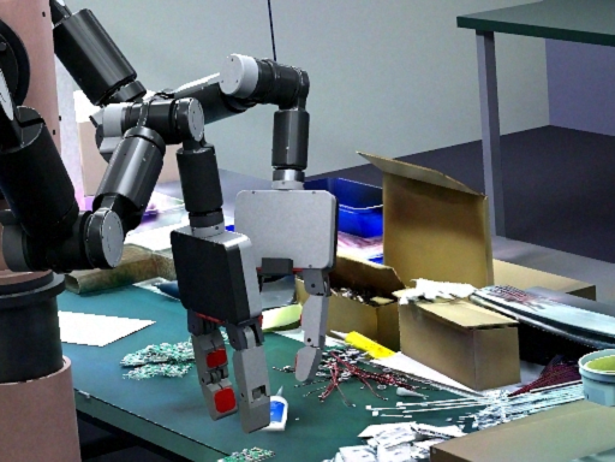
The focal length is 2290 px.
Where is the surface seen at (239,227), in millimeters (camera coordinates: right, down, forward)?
(-97, -4, 3276)

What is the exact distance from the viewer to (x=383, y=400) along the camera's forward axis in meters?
3.317

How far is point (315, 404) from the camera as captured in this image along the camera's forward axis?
10.891 ft

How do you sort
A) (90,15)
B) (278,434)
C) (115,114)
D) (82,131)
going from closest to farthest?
(115,114) < (278,434) < (90,15) < (82,131)

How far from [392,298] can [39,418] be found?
2.462 ft

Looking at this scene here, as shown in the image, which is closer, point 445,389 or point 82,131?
point 445,389

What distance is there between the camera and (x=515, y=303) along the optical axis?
133.23 inches

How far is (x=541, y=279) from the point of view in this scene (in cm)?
369.4

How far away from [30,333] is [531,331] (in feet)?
2.553

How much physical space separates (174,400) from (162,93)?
45.8 centimetres

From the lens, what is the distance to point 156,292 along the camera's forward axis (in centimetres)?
402.1

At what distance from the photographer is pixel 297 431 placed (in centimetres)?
320.7

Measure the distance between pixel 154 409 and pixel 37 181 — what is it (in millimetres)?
711

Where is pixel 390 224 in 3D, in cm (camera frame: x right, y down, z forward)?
(13.5, -1.1, 371.1)

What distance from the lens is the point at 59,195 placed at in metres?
2.762

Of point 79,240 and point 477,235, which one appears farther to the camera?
point 477,235

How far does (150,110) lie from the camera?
297.9 centimetres
